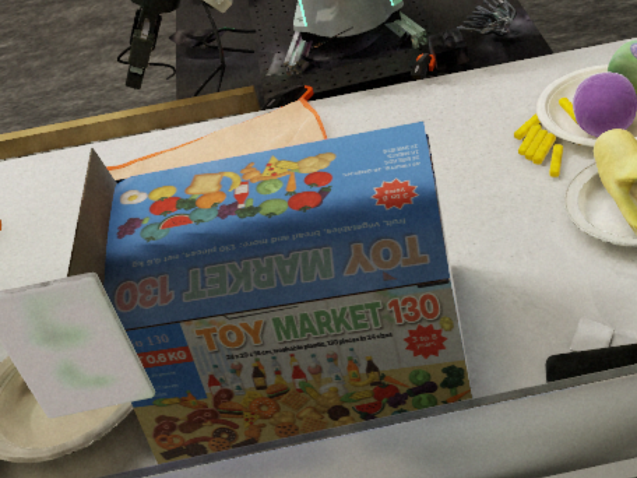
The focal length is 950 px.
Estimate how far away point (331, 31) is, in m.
1.54
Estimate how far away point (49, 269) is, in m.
1.05
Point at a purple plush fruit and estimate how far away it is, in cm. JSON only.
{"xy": [618, 109], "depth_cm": 106.1}
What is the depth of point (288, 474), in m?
0.71
